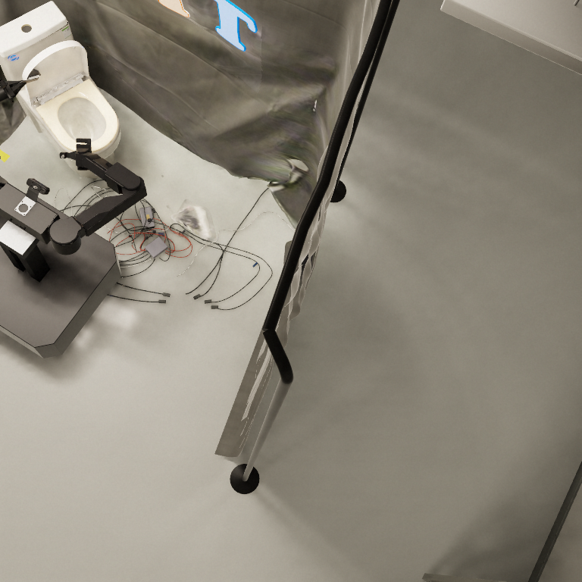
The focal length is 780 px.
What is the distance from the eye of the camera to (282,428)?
12.415ft

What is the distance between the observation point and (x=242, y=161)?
3968 mm

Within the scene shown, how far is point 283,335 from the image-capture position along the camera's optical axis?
3.867 metres

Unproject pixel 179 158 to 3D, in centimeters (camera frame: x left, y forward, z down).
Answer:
(59.8, 418.6, -70.8)

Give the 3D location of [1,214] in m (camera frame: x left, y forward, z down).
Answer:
(1.227, 3.319, -0.323)

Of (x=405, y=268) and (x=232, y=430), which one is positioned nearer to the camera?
(x=232, y=430)

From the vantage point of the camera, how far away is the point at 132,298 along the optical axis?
12.860 ft

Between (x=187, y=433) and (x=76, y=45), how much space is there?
1853 mm

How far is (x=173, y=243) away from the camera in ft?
13.206

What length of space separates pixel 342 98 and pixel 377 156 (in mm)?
1419

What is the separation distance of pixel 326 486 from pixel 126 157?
78.38 inches

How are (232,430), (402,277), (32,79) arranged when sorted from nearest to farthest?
(32,79) → (232,430) → (402,277)

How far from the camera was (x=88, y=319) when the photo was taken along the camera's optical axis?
3815mm

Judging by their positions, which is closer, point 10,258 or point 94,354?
point 10,258

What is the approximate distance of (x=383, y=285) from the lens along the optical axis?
406.6 cm

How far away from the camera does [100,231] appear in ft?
13.173

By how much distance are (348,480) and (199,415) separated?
77.6 cm

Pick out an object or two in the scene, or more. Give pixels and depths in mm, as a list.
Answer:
- toilet tank cover (10, 31): 3533 mm
- white toilet lid (35, 76): 3515 mm
- clear bag (201, 223): 4045 mm
- cream toilet seat (97, 98): 3806 mm
